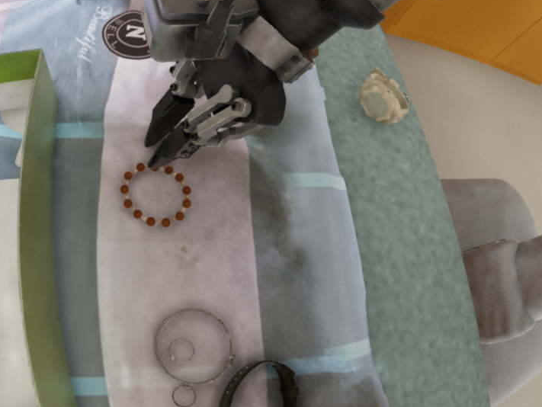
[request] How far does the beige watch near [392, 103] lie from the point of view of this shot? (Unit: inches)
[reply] About 13.8 inches
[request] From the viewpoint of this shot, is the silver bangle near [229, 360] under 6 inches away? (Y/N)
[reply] N
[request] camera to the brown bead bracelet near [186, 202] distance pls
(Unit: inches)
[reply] About 10.8 inches
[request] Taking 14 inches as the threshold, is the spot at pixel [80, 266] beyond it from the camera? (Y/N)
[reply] N
